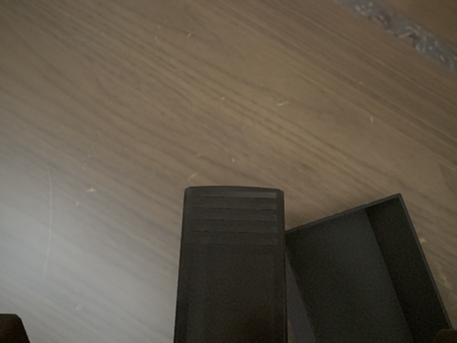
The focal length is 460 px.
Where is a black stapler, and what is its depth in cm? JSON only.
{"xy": [219, 288], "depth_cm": 15.8}
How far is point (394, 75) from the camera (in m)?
0.343
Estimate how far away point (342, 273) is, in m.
0.307
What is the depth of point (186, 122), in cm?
31.7
